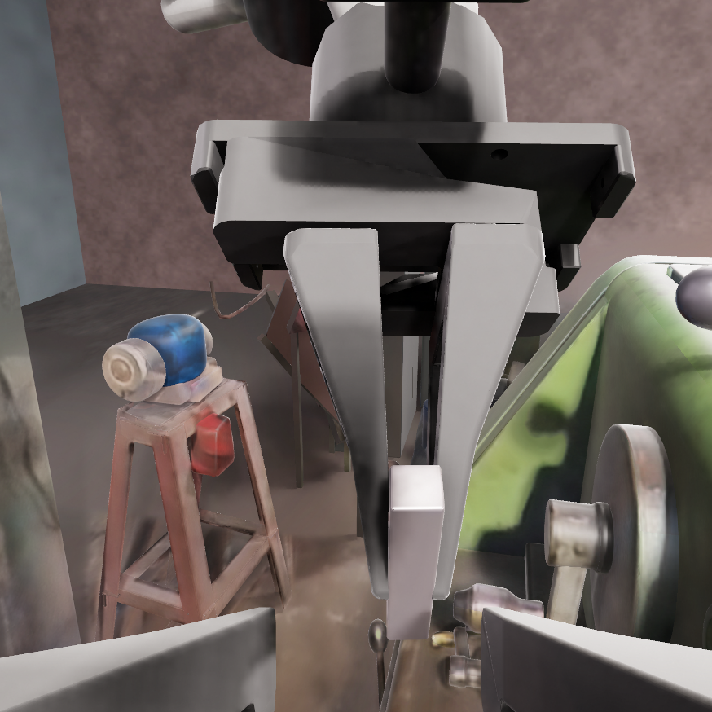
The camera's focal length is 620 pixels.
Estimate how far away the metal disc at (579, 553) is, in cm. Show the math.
Physical span ≈ 7.9 cm
Edges: (579, 502), (579, 605)
Span in the image = 605 - 502 = 103 px
Depth = focal length · physical span / span in the image = 620 · 7.9 / 103 = 47.6 cm
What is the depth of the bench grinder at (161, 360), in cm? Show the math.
Physical span ≈ 22.7 cm
Edges: (102, 369), (209, 354)
Span in the image = √((209 - 102)² + (369 - 354)²) = 108 px
Depth = focal length · physical span / span in the image = 620 · 22.7 / 108 = 130.3 cm
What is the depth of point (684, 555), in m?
0.36
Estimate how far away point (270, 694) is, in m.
0.09
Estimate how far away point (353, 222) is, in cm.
13.0
